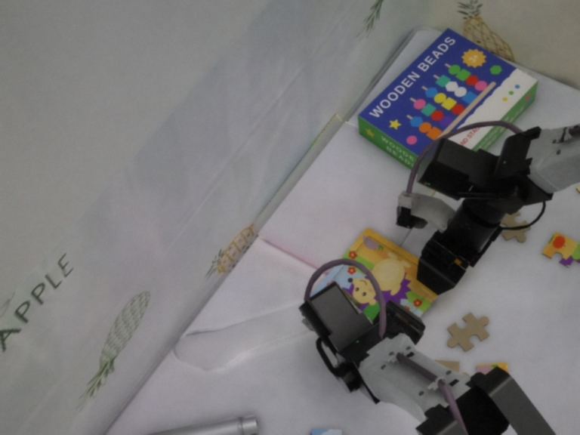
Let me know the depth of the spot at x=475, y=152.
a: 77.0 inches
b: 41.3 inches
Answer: b
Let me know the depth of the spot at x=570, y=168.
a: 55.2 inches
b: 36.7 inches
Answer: b
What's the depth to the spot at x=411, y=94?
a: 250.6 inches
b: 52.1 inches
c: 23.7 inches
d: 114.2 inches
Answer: b
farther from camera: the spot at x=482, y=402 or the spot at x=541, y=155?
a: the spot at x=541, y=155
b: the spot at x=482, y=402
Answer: a
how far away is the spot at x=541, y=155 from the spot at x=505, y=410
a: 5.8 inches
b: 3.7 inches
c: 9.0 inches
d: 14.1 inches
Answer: d
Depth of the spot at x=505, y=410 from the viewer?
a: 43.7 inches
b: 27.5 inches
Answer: b
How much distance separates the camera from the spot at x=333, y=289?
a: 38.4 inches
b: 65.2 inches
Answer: a
